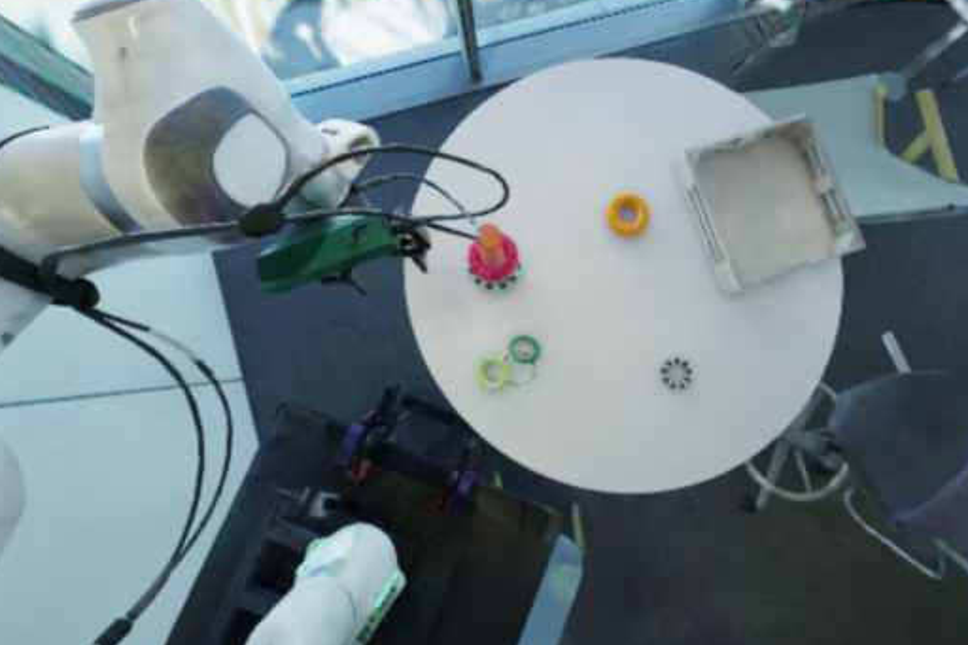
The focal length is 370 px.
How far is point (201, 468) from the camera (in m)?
0.410
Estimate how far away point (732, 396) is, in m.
0.752
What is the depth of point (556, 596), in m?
1.269
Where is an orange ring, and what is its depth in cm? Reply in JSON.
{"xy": [615, 220], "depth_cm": 75.5}
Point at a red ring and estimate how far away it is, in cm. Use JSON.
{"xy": [509, 252], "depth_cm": 68.1}
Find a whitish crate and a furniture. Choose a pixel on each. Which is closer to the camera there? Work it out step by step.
Whitish crate: at (738, 193), depth ~ 79.5 cm
Furniture: at (838, 103), depth ~ 158.2 cm
Depths: 79.5 < 158.2
Closer to the camera: whitish crate
